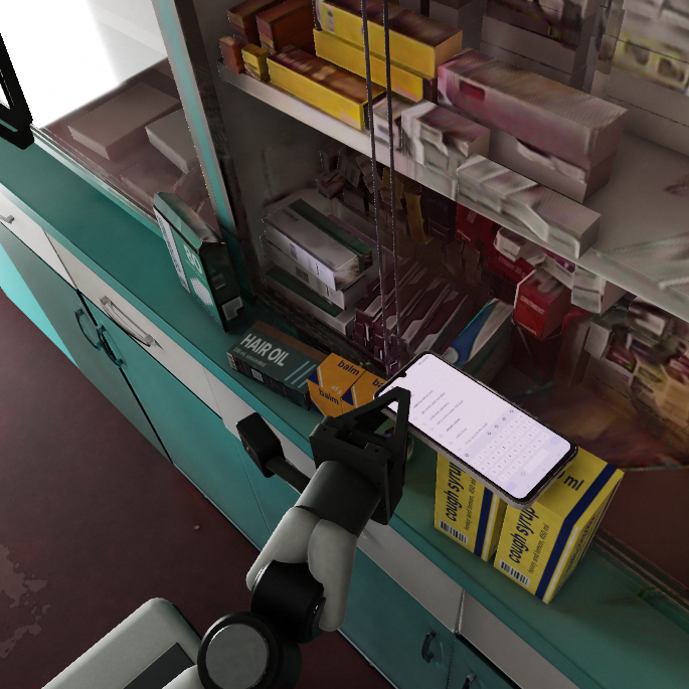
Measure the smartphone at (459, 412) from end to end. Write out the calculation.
Real span ≈ 16.6 cm
Edge pixels: (400, 369), (553, 481)
Apparent span = √((553 - 400)² + (481 - 369)²) = 190 px
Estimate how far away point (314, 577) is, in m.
0.514
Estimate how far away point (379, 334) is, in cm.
81.8
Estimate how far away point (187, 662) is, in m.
1.397
